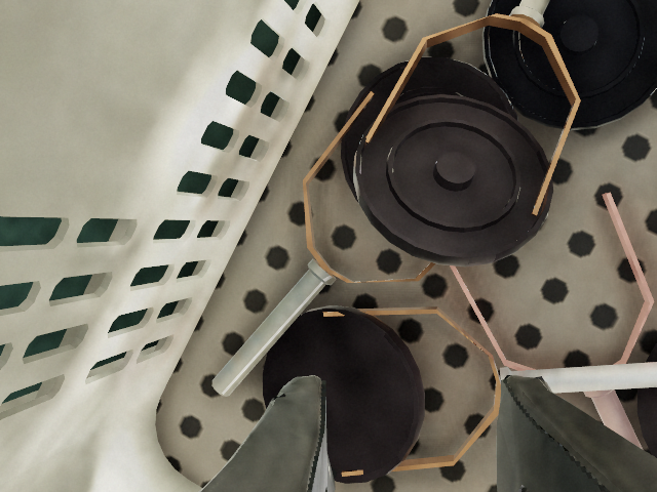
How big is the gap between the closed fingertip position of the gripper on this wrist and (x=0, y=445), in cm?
13.9

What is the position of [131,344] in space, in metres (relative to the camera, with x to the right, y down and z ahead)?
(-0.065, 0.033, 0.245)

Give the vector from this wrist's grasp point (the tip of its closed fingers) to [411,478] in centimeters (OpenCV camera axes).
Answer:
(2.2, 6.9, 19.5)

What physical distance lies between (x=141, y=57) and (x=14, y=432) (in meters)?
0.106

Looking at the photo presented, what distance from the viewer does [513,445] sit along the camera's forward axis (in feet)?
0.280

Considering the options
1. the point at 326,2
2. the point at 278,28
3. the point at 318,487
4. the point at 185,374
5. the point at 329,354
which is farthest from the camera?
the point at 185,374

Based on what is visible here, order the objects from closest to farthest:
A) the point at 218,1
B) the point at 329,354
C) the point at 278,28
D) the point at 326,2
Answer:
1. the point at 218,1
2. the point at 278,28
3. the point at 326,2
4. the point at 329,354

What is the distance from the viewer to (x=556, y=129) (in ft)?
0.899

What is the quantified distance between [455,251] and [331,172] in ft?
0.245

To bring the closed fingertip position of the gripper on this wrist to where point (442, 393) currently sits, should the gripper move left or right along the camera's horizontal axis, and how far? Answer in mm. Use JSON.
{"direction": "right", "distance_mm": 34}

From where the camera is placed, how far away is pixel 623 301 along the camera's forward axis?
27.3 centimetres

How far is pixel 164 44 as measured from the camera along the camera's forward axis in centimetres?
16.8

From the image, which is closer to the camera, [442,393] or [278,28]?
[278,28]

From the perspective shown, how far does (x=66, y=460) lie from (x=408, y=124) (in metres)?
0.161

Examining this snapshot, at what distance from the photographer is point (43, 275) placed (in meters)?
0.170

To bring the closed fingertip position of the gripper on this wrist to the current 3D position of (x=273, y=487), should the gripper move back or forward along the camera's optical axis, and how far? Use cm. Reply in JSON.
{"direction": "back", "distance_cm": 3.6}

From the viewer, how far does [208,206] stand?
0.810 feet

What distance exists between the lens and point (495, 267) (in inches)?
11.04

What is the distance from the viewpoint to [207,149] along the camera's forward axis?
222mm

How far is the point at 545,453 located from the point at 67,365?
16.3 cm

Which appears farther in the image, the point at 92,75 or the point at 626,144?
the point at 626,144

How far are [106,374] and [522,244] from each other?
141 millimetres

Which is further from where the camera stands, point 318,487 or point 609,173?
point 609,173

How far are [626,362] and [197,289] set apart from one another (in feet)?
0.534

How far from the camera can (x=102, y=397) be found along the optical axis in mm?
243

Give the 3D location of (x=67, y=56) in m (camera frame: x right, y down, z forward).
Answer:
(-0.049, -0.036, 0.138)

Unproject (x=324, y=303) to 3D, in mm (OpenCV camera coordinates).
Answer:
(-1, 23, 293)
